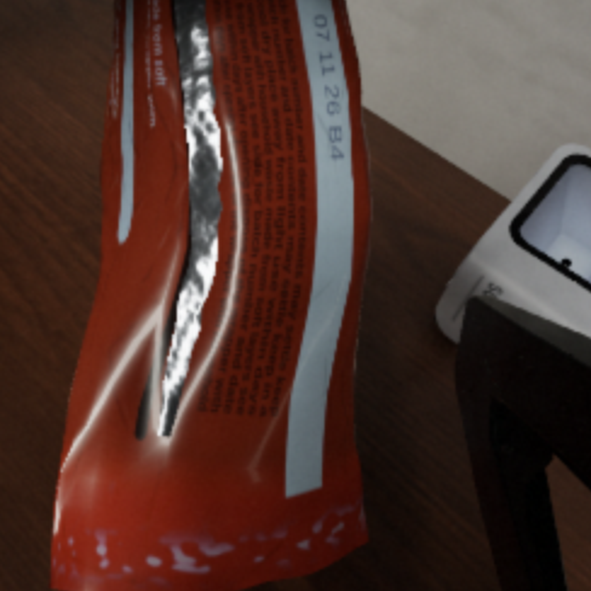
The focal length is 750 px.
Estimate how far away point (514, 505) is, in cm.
8.1
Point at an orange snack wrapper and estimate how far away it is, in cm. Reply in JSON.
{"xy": [161, 471], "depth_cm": 10.9}
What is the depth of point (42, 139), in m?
0.48
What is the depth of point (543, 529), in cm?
8.1
